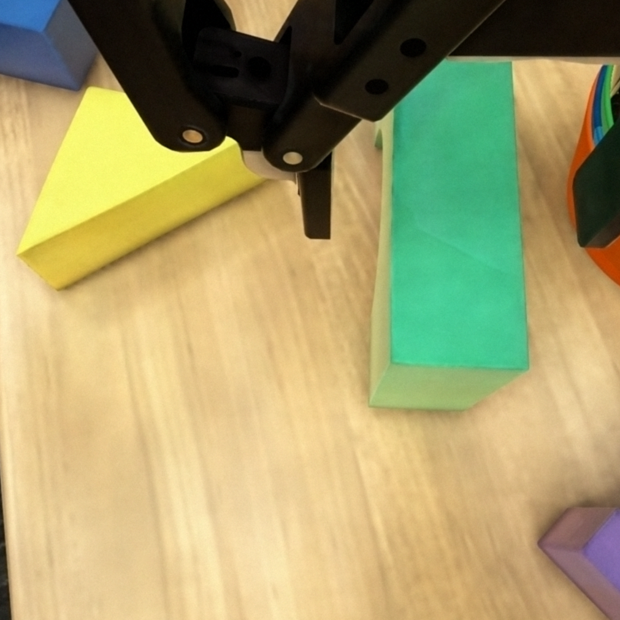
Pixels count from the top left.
Q: Which of the point at (373, 114) and the green block at (464, 355) is at the front, depth-wise? Format: JSON
A: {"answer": "point at (373, 114)"}
Q: Given 2 meters, is the point at (7, 617) nearer the camera than that? Format: JSON
A: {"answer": true}
Q: please estimate depth for the point at (614, 41)
[metres] Format: JSON
A: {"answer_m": 0.087}
Q: In this picture, how far from the camera is the point at (264, 315) in metres? Format: JSON
A: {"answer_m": 0.241}
Q: distance from the green block at (464, 355) to the point at (373, 114) in metres? Format: JSON
A: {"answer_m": 0.082}
